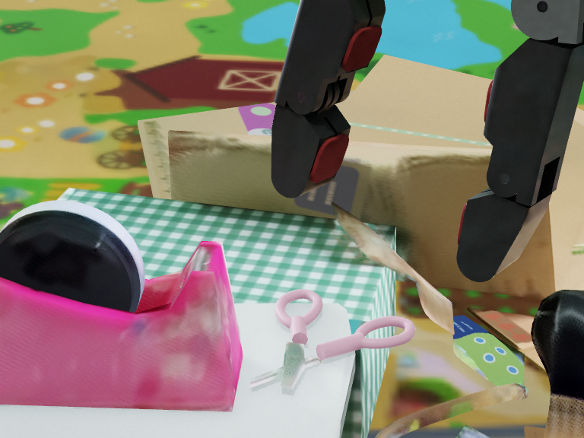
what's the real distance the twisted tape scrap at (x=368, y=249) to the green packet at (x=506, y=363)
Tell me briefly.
Somewhere around 17.4 centimeters.
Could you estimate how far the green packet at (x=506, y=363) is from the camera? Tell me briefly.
108.4 centimeters.
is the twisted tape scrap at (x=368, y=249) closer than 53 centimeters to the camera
no
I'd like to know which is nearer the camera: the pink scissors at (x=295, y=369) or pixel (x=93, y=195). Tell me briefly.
That's the pink scissors at (x=295, y=369).
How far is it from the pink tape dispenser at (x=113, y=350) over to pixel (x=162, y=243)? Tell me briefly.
Somewhere around 41.5 centimeters.
